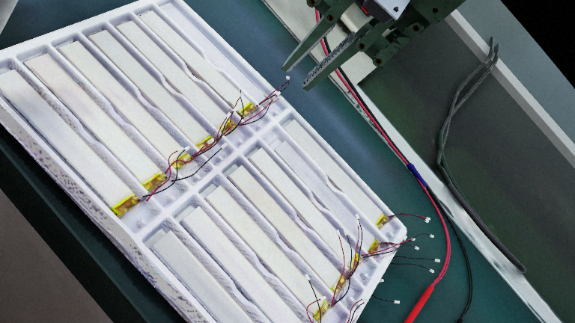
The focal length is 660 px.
Could you estimate how far point (111, 256) is from the camera?
Answer: 439 millimetres
What's farther from the viewpoint: point (453, 122) or point (106, 108)?
Answer: point (453, 122)
What distance is point (371, 37) from the camera at?
Answer: 556 millimetres
Which one is more distant from the lens: point (423, 281) or point (400, 84)?
Answer: point (400, 84)
In this picture, how far from the camera is point (334, 78)?
Answer: 747 millimetres
Please determine how far apart point (400, 84) and point (111, 256) are.
Answer: 542 millimetres
Q: distance between point (371, 37) and point (453, 122)?
Answer: 398 millimetres
